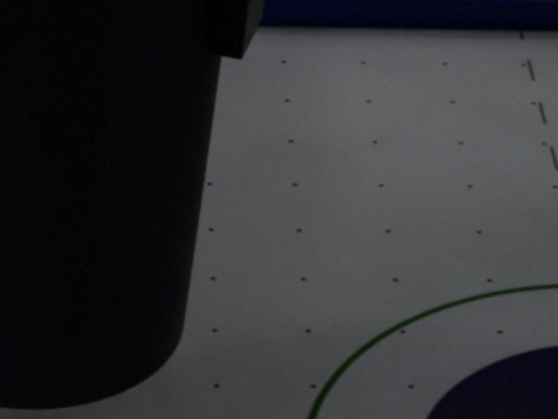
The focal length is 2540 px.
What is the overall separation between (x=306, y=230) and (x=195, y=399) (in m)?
0.09

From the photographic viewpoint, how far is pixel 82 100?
20.62 inches

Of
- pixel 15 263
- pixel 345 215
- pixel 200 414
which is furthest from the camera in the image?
pixel 345 215

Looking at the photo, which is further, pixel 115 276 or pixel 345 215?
pixel 345 215

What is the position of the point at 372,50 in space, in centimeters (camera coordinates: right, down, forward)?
(3.0, -5.2, 82.0)

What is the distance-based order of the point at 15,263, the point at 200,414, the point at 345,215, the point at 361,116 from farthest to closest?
the point at 361,116
the point at 345,215
the point at 200,414
the point at 15,263

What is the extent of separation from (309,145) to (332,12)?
7.8cm

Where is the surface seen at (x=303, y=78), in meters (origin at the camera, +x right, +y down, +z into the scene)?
(0.008, -0.041, 0.801)

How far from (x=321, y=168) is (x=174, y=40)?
22.9 cm

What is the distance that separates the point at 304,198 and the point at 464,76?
0.09 meters

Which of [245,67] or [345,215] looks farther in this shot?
[245,67]

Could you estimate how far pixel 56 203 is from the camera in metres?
0.54

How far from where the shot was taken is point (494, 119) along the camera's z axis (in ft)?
2.57

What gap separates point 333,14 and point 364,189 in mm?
103

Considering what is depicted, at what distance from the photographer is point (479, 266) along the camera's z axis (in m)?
0.71

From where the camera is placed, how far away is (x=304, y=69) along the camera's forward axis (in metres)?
0.81

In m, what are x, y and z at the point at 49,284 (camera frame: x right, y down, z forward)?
(-0.050, 0.016, 0.551)

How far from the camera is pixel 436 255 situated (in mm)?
715

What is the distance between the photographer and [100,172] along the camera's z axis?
536mm

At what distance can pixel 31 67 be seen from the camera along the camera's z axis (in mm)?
517

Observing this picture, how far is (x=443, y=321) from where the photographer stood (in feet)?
2.25

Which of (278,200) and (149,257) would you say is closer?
(149,257)

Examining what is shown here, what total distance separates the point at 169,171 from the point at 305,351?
0.13 metres
